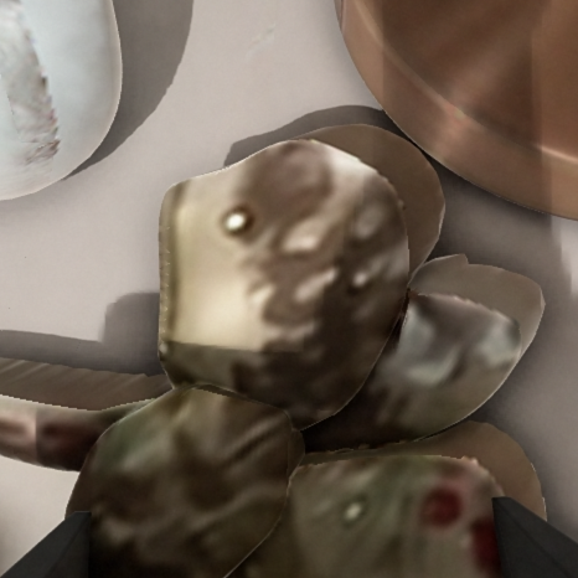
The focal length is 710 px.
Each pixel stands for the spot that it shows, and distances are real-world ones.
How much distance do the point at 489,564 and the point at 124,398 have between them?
6.0cm

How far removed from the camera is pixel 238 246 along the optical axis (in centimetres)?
10.7

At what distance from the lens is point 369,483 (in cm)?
10.7

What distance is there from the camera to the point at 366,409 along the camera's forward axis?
0.110 meters

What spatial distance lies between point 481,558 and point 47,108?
9.1 centimetres

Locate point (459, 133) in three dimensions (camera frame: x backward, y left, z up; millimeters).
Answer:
(-127, -31, 28)

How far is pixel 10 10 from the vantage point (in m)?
0.094

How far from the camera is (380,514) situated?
0.107m

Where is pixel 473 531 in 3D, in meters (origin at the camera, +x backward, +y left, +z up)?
(-0.106, -0.027, -0.036)

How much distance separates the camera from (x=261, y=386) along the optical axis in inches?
4.27

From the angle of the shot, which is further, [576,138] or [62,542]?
[576,138]

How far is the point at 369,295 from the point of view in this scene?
0.108 metres

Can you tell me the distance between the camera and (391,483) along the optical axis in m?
0.107

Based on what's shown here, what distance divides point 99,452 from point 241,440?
0.022 meters

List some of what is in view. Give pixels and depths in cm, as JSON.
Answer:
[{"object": "glossy brown ornament", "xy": [207, 517], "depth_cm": 10.2}]

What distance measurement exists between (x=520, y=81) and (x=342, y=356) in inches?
2.31
